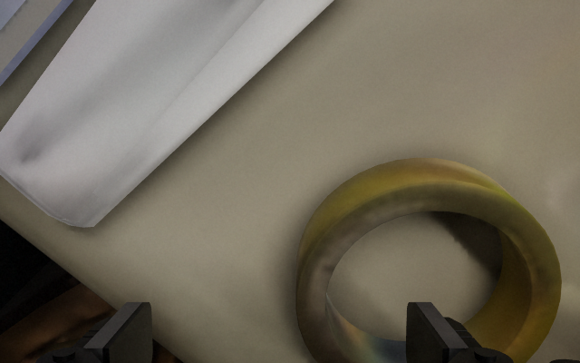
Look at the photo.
the yellow tape roll at pixel (x=435, y=179)–the spot at (x=262, y=32) distance (cm): 7.0
camera-to-yellow tape roll at pixel (x=435, y=179) distance (cm): 15.7
the spot at (x=391, y=209) distance from lens (cm): 15.8
